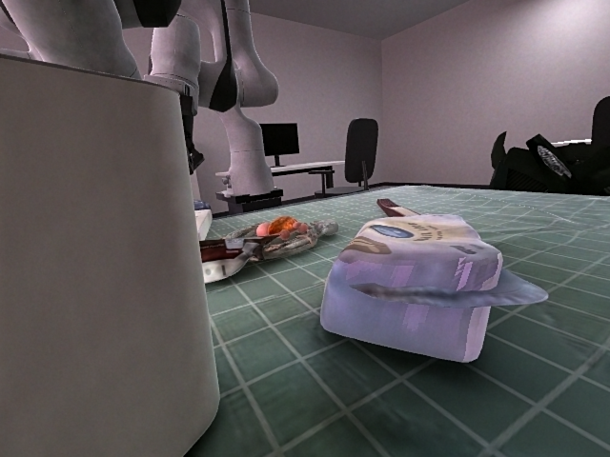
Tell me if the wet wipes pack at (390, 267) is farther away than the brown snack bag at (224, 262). No.
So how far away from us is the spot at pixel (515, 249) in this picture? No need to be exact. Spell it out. Thirty-four centimetres.
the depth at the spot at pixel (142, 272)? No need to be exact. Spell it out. Eleven centimetres.
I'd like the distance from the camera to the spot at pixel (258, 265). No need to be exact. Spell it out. Thirty-seven centimetres.
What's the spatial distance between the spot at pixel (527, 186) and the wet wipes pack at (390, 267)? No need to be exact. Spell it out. Eighty-five centimetres.
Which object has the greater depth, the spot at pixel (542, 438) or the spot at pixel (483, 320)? The spot at pixel (483, 320).
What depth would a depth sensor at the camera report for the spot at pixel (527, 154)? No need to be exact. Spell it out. Seventy-four centimetres.
